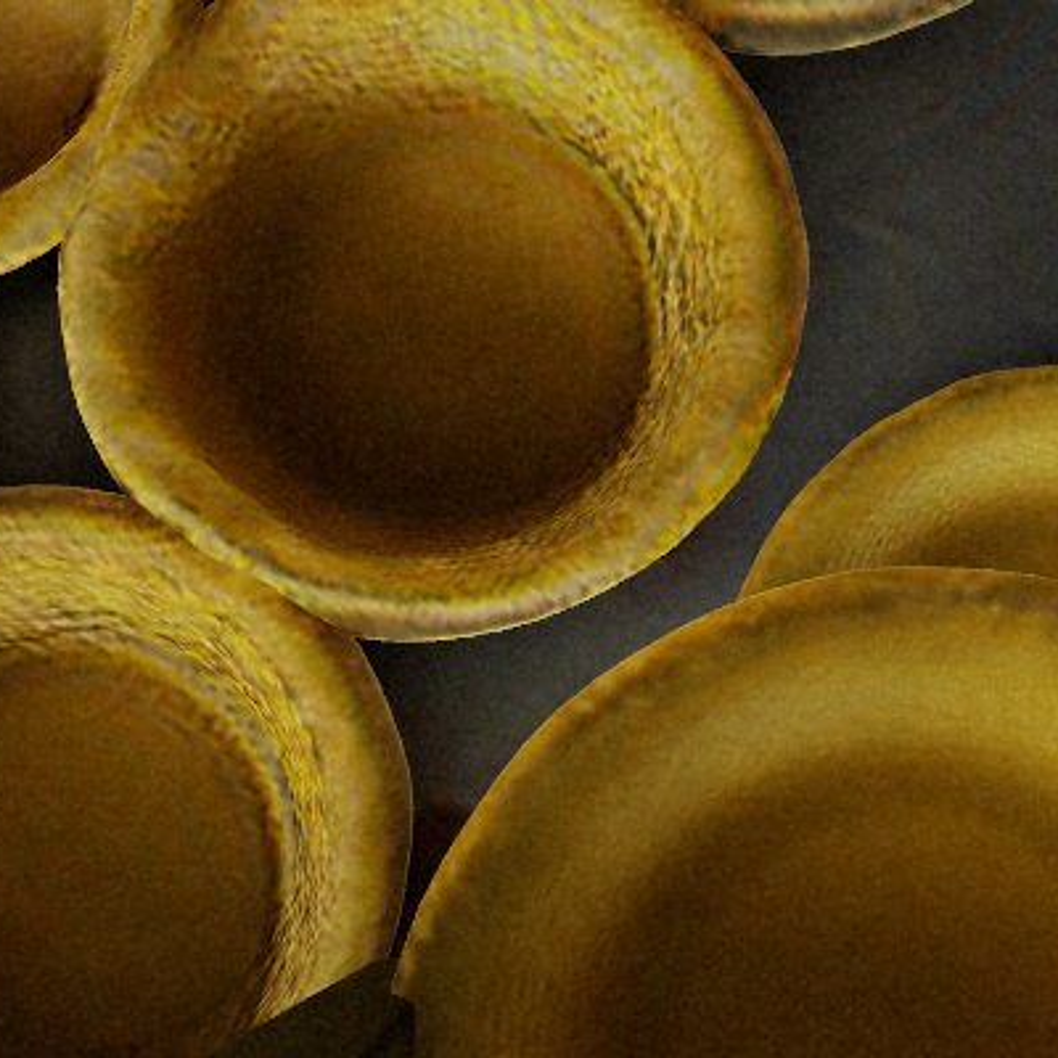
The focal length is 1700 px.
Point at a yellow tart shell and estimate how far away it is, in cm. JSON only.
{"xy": [390, 411], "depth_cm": 16.5}
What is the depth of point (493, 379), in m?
0.17
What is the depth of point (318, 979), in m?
0.14
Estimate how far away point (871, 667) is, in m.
0.10
